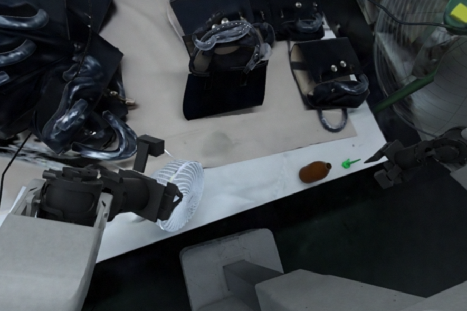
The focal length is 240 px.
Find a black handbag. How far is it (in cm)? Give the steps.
Location: (325, 61)
Endpoints: (320, 39), (346, 123)
Size in pixels = √((346 − 320)² + (123 − 39)²) = 88 px
Real size ≈ 31.9 cm
Distance = focal length × real size ÷ size in pixels = 240 × 31.9 ÷ 88 = 87.0 cm
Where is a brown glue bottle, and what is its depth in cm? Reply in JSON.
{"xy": [307, 171], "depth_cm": 74.8}
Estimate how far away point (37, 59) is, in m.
0.562
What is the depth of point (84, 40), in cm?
65.4
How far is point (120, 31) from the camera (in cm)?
77.8
